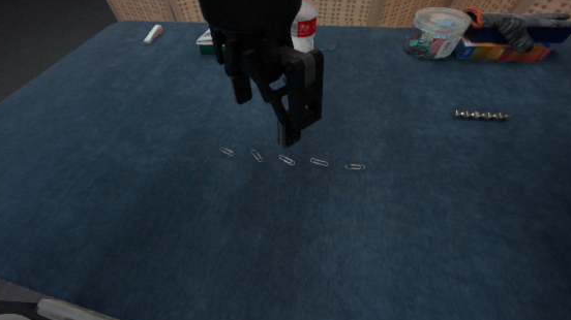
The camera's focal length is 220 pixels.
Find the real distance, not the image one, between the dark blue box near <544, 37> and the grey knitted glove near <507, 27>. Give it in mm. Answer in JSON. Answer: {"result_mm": 85}
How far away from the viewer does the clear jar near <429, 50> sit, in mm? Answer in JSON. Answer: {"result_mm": 495}
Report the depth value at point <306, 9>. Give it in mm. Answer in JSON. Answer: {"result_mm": 417}
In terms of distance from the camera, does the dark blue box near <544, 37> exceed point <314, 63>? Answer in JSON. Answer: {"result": true}
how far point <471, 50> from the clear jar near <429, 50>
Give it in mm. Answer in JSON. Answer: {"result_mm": 78}
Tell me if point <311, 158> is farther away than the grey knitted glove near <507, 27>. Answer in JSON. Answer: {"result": false}
